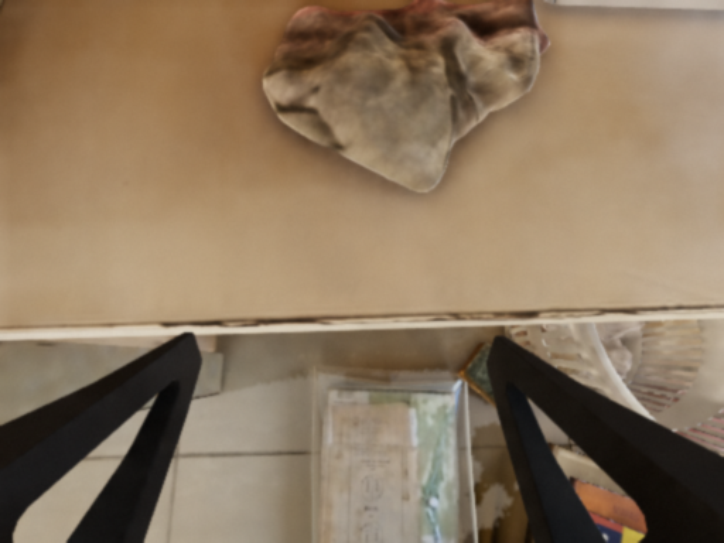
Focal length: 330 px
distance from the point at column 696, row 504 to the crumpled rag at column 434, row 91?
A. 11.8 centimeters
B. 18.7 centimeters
B.
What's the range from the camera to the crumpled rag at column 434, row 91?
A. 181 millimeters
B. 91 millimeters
A.
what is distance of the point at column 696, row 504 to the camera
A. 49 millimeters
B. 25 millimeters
A.
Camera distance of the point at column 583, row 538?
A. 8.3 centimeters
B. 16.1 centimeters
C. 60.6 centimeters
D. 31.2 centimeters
A.
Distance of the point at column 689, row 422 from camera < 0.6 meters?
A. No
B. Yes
B.
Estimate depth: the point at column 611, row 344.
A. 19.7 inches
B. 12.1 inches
A.
